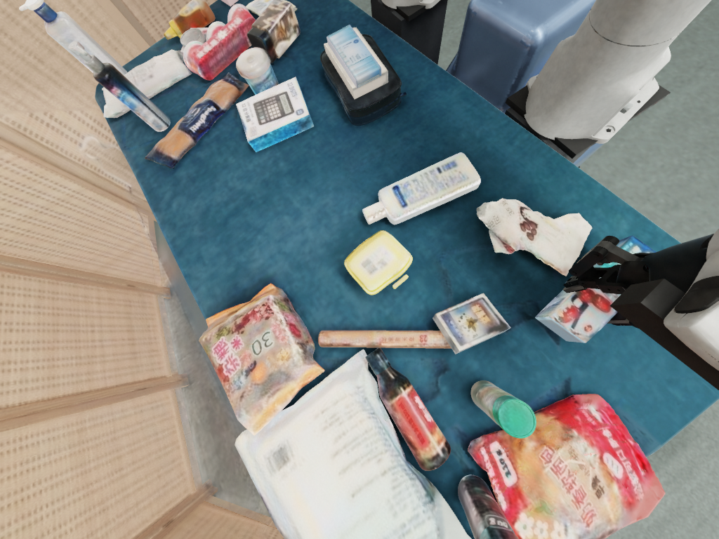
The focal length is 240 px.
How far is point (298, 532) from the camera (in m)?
0.306
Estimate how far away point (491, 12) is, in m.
0.512
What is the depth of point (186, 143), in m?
0.559
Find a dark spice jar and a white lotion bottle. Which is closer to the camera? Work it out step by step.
Dark spice jar: at (475, 494), depth ≈ 29.4 cm
White lotion bottle: at (425, 196), depth ≈ 41.2 cm
Depths: 29.4 < 41.2
Closer to the camera: dark spice jar
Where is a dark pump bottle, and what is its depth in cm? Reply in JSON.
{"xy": [116, 88], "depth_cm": 49.7}
